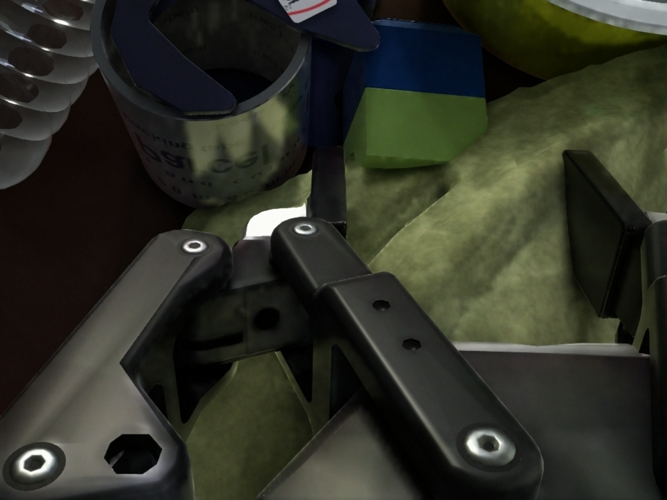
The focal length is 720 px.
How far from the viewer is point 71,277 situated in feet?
0.648

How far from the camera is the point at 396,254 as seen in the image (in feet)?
0.515

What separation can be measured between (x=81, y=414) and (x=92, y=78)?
0.520ft

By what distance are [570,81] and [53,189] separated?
0.145 metres

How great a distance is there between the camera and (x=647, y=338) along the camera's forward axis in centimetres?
10.6

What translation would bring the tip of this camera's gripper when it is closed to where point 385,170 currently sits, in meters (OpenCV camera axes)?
(-0.014, -0.003, 0.008)

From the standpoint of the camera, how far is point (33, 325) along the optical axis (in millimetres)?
193

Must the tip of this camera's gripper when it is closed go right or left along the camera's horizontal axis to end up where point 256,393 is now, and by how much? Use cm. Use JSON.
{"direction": "left", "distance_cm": 4.3}

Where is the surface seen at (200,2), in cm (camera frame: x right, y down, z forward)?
(-3.5, -6.5, 18.9)

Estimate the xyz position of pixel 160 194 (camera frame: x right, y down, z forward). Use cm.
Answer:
(-5.0, -1.6, 20.7)

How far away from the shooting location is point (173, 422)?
108mm

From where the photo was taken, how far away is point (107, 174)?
8.19 inches

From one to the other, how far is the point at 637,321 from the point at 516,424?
6.4 centimetres

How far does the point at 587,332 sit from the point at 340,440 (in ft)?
0.286

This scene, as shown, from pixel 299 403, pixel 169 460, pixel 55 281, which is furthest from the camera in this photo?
pixel 55 281

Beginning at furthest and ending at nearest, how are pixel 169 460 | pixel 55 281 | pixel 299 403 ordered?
pixel 55 281
pixel 299 403
pixel 169 460

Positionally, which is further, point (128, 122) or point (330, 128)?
point (330, 128)

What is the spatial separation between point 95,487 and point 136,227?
5.31 inches

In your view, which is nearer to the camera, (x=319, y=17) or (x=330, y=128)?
(x=319, y=17)

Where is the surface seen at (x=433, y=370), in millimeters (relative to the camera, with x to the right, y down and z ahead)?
(12, 14, 86)

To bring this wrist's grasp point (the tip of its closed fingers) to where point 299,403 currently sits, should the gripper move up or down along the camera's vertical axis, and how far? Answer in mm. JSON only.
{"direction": "down", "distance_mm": 48}

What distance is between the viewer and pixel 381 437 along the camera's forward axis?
8.6 cm

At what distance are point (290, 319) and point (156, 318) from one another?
0.096 feet

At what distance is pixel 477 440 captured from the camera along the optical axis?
0.249 feet

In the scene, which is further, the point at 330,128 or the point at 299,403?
the point at 330,128

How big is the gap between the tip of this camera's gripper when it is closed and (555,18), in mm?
55

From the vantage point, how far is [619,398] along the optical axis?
0.092m
